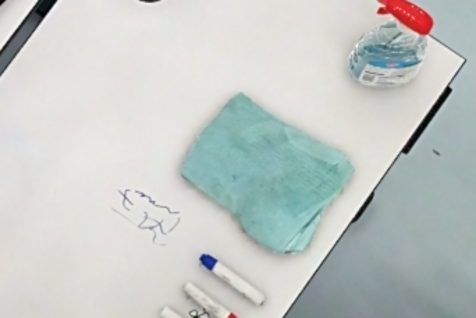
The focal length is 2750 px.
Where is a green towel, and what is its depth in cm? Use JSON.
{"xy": [284, 184], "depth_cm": 444.6}
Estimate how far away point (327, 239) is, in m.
4.460
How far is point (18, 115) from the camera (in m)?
4.491
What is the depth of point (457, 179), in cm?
529.9
